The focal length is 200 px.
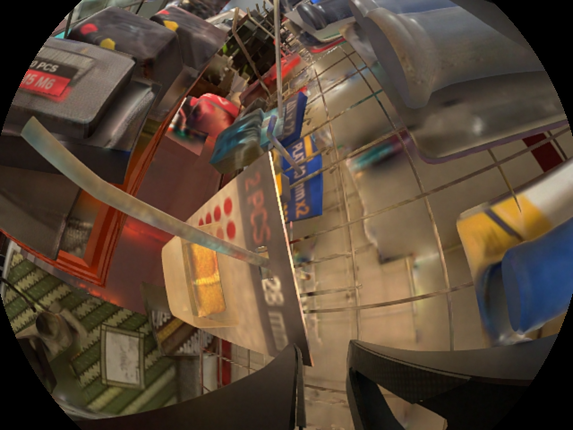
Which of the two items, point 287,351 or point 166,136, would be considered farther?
point 166,136

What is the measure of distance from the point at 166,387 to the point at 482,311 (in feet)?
1.244

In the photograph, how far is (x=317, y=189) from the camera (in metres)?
0.145

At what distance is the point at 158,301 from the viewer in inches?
9.47

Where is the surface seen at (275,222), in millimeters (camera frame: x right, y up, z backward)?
(-4, -3, -80)

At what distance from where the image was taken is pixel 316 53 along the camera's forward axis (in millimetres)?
117

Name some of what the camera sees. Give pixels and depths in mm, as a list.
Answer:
- wall hook (89, 179): 28 mm
- wire wall grid (446, 279): 68 mm

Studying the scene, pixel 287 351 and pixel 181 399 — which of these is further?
pixel 181 399

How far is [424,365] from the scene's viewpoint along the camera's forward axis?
0.025 meters

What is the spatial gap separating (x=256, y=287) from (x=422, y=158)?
88mm

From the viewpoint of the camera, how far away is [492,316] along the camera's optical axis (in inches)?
1.67

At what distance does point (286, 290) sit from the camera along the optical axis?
7.5 cm

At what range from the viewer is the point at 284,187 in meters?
0.157

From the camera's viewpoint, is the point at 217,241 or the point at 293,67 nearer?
the point at 217,241

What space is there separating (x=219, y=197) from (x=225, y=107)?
13.70 inches

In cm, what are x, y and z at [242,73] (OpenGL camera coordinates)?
(-9.3, 29.9, -35.2)

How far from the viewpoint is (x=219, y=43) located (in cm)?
16.3

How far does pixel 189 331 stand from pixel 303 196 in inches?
10.38
